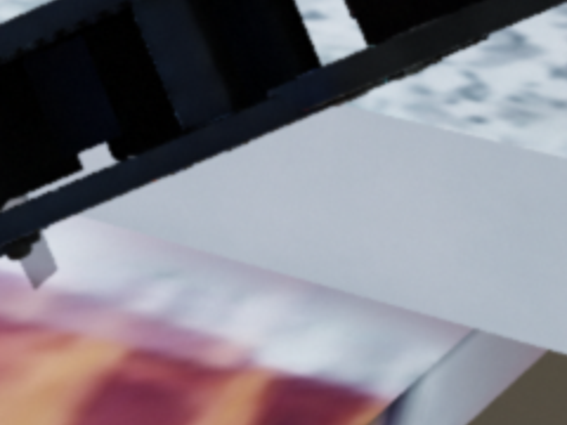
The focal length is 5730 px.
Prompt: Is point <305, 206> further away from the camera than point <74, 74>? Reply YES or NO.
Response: YES

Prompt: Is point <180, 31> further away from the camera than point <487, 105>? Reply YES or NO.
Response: NO

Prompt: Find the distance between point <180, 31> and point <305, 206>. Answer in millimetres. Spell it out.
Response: four hundred twenty-six millimetres

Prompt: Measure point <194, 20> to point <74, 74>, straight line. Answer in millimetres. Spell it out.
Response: eighteen millimetres

